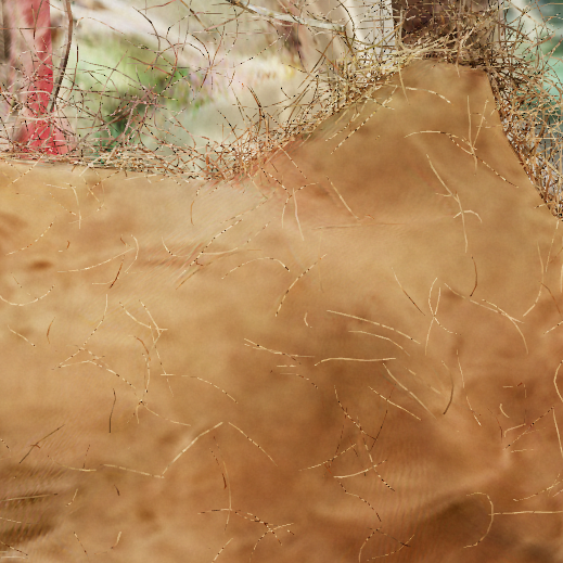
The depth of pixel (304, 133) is 1180 mm.
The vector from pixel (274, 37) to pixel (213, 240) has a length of 212 mm.
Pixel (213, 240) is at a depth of 1156 mm.
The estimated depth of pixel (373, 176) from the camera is 1160 mm.
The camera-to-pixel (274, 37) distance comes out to 1358 mm.
